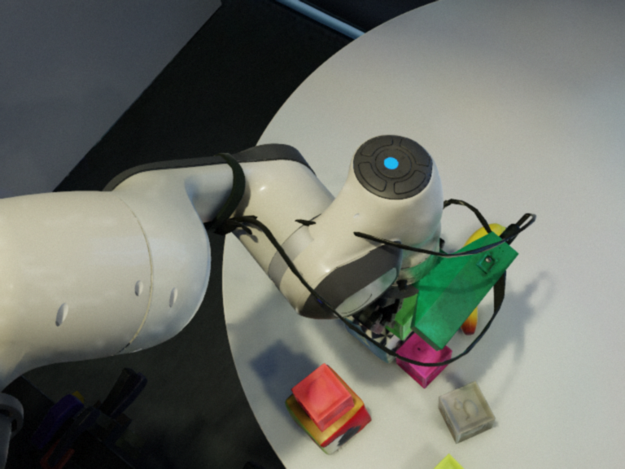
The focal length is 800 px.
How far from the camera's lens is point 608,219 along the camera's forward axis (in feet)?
3.856

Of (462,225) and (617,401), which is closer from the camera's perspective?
(617,401)

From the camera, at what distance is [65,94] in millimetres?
2034

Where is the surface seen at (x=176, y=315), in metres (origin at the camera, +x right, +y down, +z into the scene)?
(-0.090, 0.053, 0.527)

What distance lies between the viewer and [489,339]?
1119 millimetres

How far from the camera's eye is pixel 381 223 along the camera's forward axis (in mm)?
685

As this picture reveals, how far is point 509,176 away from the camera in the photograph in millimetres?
1224

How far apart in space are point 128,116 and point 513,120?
1315 millimetres

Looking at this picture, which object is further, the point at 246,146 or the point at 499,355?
the point at 246,146

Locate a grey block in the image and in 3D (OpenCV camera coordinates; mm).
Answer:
(477, 414), at (211, 231, 1026)

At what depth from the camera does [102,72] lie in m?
2.106

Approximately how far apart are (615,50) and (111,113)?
1398 millimetres

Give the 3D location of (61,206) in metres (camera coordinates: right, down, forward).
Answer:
(-0.149, -0.017, 0.476)

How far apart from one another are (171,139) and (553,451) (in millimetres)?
1473

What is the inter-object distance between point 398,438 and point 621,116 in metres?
0.610

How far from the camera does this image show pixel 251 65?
7.532 feet

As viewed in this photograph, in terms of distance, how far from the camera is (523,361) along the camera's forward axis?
110.0 centimetres

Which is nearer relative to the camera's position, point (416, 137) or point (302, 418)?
point (302, 418)
